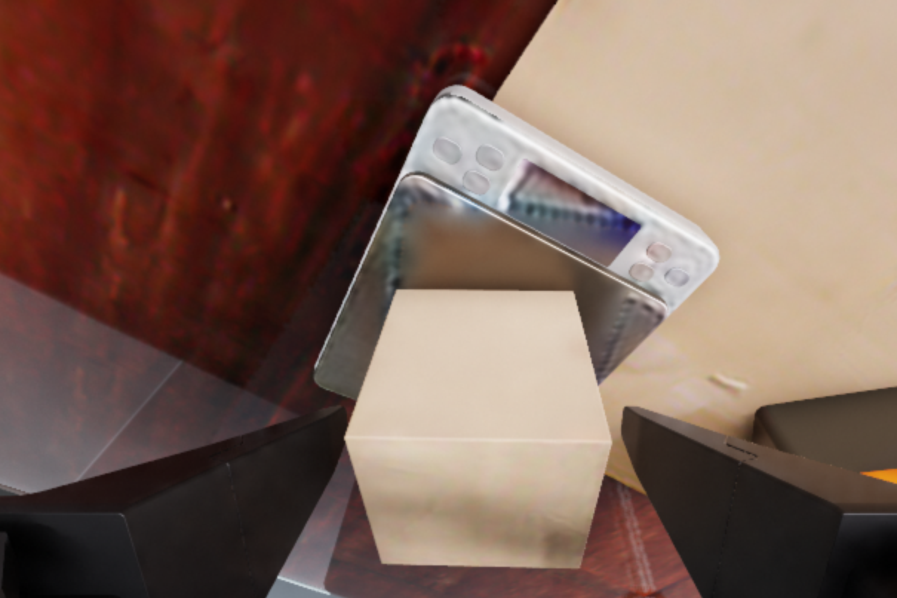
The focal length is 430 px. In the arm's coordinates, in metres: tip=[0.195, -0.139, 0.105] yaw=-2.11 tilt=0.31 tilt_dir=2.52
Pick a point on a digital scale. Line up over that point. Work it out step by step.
Digital scale: pixel (538, 207)
Spot straight below the gripper: (486, 353)
Gap right in the picture ≈ 0.016 m
Gap up in the picture ≈ 0.056 m
Picture right, in the arm's axes = (cos(yaw), sin(yaw)) = (cos(-2.11), sin(-2.11)) = (-0.513, -0.858)
Picture up, in the arm's axes = (-sin(yaw), cos(yaw)) = (0.858, -0.513)
Move = gap right * picture right + gap up * picture up = 0.016 * (-0.513, -0.858) + 0.056 * (0.858, -0.513) = (0.040, -0.042) m
New position = tip + move = (0.195, -0.139) + (0.040, -0.042) = (0.235, -0.181) m
Distance to move = sqrt(0.040^2 + (-0.042)^2) = 0.058 m
Lined up to begin with (within 0.02 m)? 0.058 >= 0.02, so no
